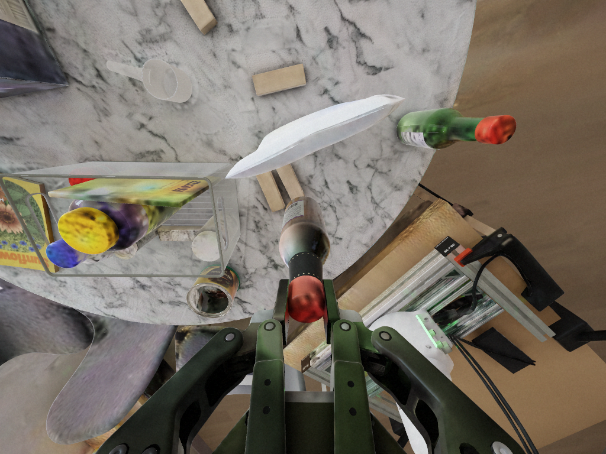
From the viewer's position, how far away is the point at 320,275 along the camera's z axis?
0.161 m

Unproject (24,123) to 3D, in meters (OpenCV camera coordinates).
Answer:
(-0.440, -0.163, 0.353)

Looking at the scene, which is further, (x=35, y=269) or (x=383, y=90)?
(x=35, y=269)

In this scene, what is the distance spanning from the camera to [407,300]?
1.660 feet

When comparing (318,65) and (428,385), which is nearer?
(428,385)

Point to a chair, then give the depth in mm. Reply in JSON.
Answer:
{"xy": [113, 352], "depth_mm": 807}

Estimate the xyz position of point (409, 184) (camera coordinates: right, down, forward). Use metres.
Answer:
(0.194, -0.078, 0.407)

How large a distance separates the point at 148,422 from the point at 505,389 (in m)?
1.058

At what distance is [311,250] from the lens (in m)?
0.180

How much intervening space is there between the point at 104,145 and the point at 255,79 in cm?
27.5

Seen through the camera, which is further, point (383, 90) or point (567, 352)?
point (567, 352)

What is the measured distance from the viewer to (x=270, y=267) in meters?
0.474

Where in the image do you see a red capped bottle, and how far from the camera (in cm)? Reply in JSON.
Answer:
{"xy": [304, 250], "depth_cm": 17.9}

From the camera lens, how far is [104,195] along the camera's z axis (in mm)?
248

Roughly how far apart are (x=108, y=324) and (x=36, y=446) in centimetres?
88.8

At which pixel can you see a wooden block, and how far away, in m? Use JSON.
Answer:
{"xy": [283, 79], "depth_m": 0.323}

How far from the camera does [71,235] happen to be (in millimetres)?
254

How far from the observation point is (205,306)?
45.9cm

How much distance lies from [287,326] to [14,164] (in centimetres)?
56.1

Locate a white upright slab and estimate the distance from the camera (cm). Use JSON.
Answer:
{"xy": [312, 131], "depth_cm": 14.8}

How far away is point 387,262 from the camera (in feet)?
1.667
